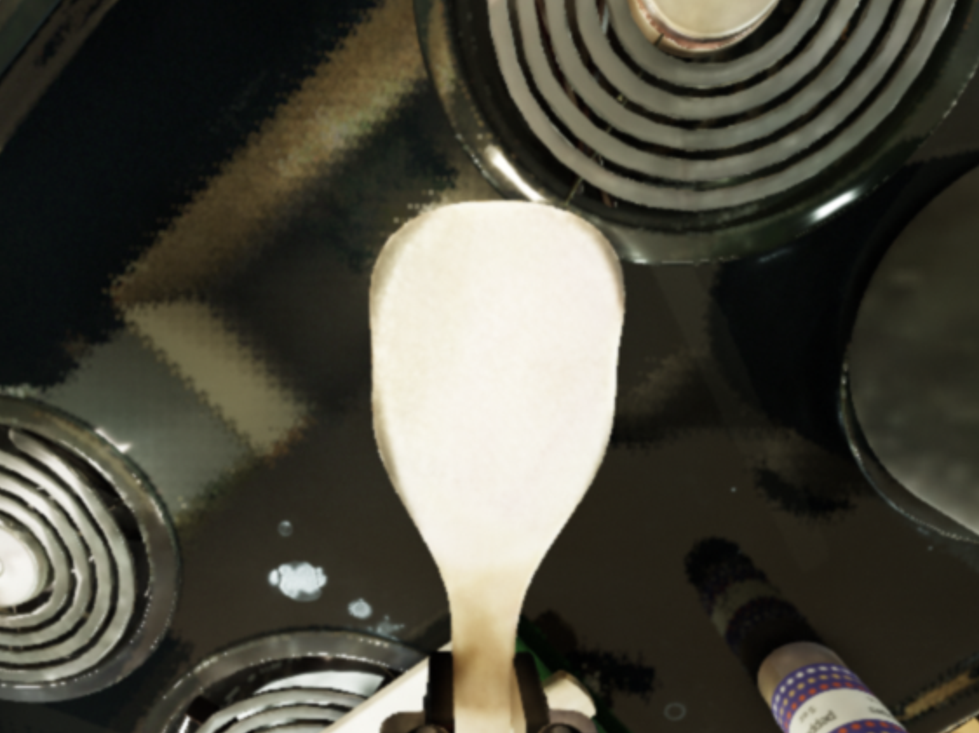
Prompt: Distance of the small spice bottle at (859, 730) from the gripper fingertips?
1. 0.040 meters
2. 0.067 meters
3. 0.187 meters
4. 0.112 meters
Response: 3. 0.187 meters

